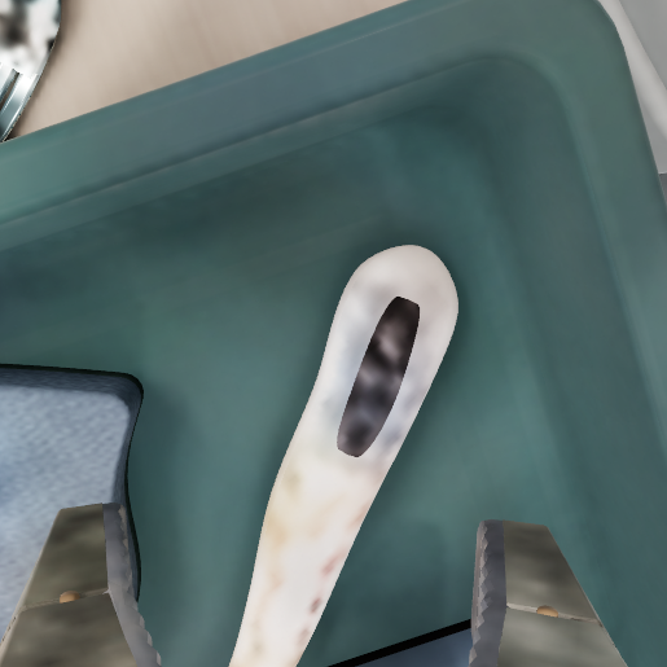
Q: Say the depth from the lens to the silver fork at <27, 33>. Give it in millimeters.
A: ~239 millimeters
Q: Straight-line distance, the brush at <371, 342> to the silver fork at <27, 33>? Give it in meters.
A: ~0.127 meters
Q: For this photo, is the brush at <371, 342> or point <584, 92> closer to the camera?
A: point <584, 92>
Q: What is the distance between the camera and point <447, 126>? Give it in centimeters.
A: ~25.1 centimeters
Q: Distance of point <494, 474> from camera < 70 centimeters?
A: yes
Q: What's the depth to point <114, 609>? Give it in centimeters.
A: ~13.6 centimeters
